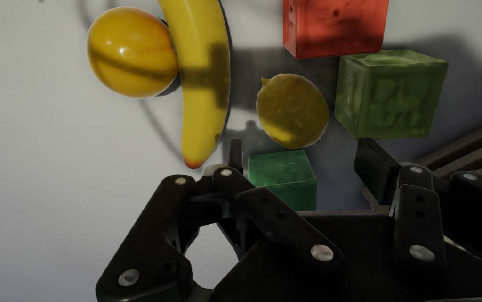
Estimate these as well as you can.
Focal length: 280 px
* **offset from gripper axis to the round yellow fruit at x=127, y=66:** 105 millimetres left, then 43 millimetres up
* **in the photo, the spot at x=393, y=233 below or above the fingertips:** below
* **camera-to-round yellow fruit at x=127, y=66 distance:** 178 millimetres
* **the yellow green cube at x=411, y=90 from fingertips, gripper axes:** 82 millimetres right, then 26 millimetres up, then 35 millimetres forward
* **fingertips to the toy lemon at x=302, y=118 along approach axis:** 33 millimetres
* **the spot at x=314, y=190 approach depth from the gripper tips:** 34 millimetres
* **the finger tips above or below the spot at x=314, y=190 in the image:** above
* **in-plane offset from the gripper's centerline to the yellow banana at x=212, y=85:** 54 millimetres left, then 27 millimetres up
